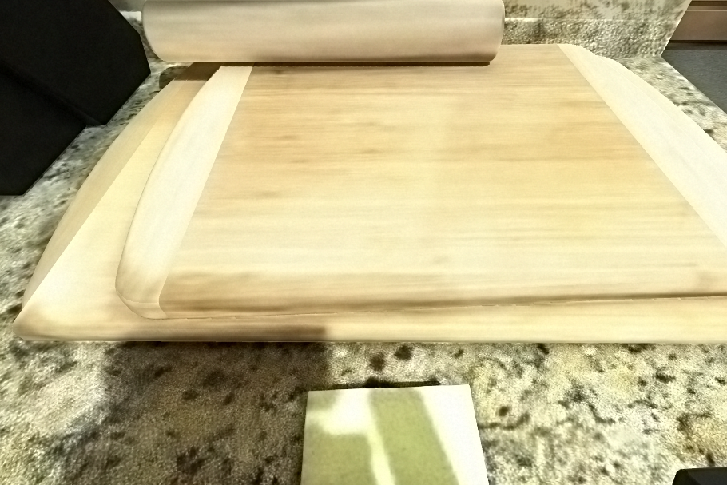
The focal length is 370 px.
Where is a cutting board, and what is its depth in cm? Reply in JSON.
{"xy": [410, 144], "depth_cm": 25.0}
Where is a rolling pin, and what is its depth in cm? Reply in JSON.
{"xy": [466, 21], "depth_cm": 29.3}
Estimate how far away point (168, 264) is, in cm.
18.4
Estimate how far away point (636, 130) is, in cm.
26.0
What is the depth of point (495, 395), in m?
0.18
